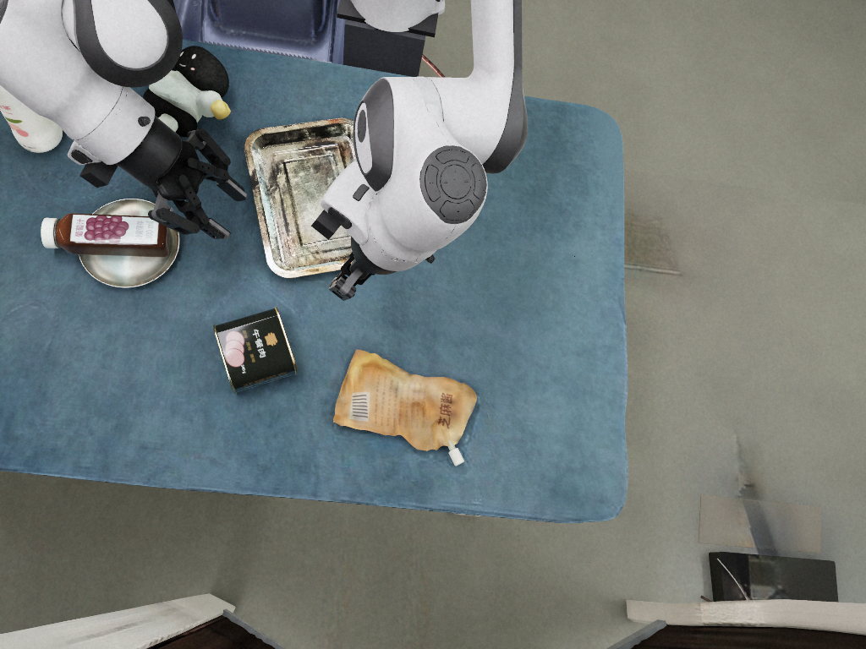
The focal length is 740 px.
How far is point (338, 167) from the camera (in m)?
1.169
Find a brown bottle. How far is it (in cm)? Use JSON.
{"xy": [106, 231], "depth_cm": 102.7}
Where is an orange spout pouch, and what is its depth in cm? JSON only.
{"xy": [413, 396], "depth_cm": 105.5}
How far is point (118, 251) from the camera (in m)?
1.043
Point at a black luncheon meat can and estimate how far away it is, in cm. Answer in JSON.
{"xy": [254, 347], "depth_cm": 100.6}
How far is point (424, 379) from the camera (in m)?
1.066
